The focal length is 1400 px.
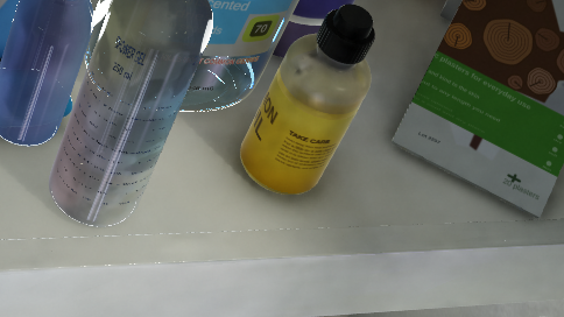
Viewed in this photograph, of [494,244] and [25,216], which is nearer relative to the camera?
[25,216]

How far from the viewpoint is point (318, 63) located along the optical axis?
70.4 centimetres

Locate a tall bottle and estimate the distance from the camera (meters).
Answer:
(118, 163), 0.657 meters

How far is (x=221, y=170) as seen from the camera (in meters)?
0.753

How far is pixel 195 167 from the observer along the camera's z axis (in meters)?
0.748

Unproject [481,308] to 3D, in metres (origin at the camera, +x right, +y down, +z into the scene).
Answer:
(0.164, 0.123, 1.156)

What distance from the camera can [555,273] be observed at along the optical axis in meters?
0.833

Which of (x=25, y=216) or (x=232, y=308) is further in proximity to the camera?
(x=232, y=308)

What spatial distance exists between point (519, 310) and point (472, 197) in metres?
0.323

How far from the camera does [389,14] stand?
2.965 feet

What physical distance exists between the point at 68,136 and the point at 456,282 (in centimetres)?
25.8

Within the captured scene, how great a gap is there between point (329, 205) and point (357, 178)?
0.103 ft

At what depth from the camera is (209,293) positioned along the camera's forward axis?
0.729 meters

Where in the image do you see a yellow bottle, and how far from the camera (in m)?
(275, 148), 0.731 m

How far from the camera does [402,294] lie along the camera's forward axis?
794mm

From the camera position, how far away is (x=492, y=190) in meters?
0.814

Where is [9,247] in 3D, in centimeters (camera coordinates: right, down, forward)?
(-13.0, 4.3, 66.7)

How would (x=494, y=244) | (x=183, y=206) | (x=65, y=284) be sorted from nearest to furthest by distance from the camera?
(x=65, y=284) → (x=183, y=206) → (x=494, y=244)

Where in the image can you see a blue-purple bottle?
(26, 60)

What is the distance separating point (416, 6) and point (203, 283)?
289 mm
